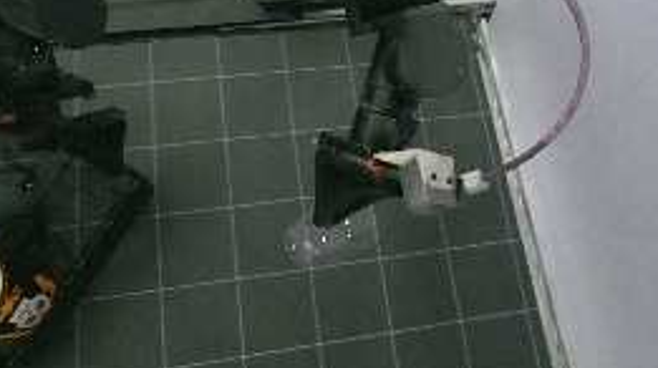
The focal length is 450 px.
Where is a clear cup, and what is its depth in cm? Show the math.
Pixel: (308, 248)
Edge pixels: (284, 249), (373, 211)
Apparent size = sqrt((373 - 284)**2 + (249 - 211)**2) = 97 px
Physical size ~ 11.5 cm
Depth = focal length * physical size / apparent size = 450 * 11.5 / 97 = 53.4 cm
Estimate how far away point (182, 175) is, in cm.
67.7
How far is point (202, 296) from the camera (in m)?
0.638
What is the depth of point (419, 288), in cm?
67.1
